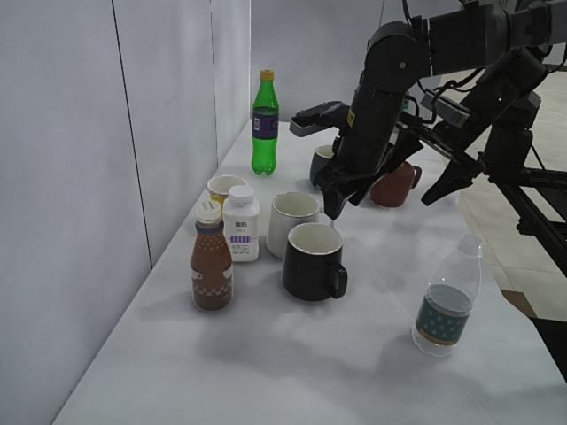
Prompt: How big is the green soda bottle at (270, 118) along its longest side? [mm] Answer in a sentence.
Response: It's about 209 mm long.

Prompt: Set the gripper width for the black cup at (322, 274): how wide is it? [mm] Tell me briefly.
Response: Looks like 87 mm.

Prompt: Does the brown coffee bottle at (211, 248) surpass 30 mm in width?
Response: Yes.

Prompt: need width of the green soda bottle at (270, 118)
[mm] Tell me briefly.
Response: About 60 mm across.

